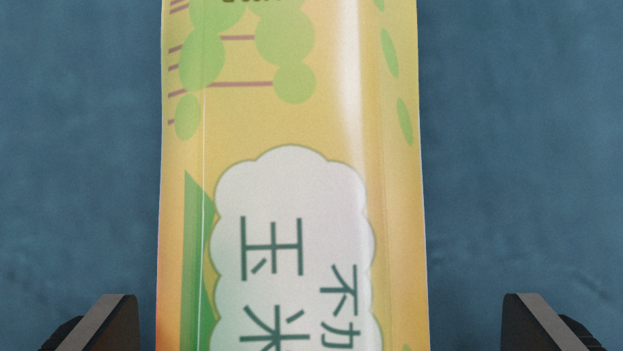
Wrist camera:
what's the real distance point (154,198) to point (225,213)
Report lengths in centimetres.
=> 6.6
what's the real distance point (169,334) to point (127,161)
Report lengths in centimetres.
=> 7.2
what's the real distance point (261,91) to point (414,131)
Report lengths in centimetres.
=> 3.5
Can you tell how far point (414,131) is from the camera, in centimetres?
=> 13.6
